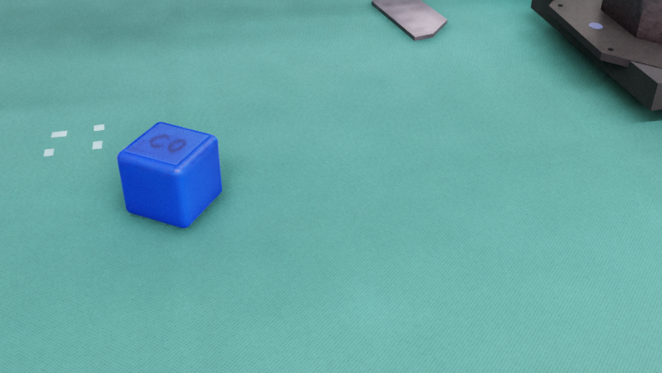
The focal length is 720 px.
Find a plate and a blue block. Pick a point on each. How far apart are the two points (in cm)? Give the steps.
Plate: pixel (420, 25), depth ≈ 63.0 cm
Blue block: pixel (173, 174), depth ≈ 37.1 cm
Offset in the image plane ≈ 17.0 cm
Depth offset = 63.0 - 37.1 = 25.9 cm
Total distance = sqrt(offset in the image plane^2 + depth offset^2) = sqrt(17.0^2 + 25.9^2) = 31.0 cm
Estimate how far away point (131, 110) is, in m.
0.492
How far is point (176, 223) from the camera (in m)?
0.388
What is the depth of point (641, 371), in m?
0.327
